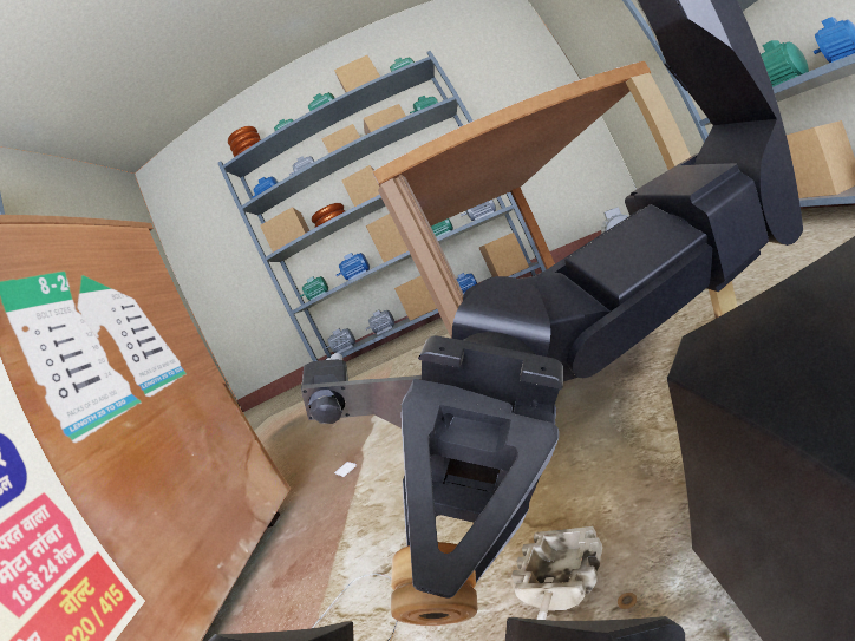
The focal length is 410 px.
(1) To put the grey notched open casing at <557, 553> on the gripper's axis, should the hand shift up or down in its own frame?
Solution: Down.
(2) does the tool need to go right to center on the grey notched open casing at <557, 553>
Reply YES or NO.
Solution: YES.
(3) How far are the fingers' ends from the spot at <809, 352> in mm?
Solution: Approx. 317 millimeters.
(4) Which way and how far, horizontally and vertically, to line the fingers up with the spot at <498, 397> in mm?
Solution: Right 35 millimeters, up 94 millimeters.
